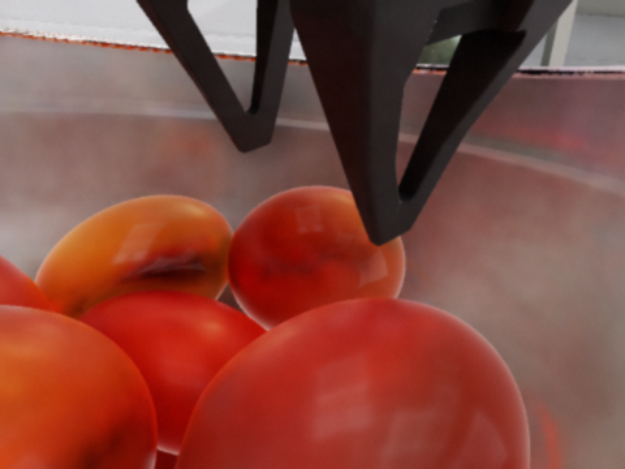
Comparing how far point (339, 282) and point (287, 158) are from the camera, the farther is point (287, 158).
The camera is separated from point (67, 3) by 37 inches.
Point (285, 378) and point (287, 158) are 6 inches apart.
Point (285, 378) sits 3 inches from the camera.
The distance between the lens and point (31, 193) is 7 inches.
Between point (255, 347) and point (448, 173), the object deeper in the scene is point (448, 173).
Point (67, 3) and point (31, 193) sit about 37 inches from each other.
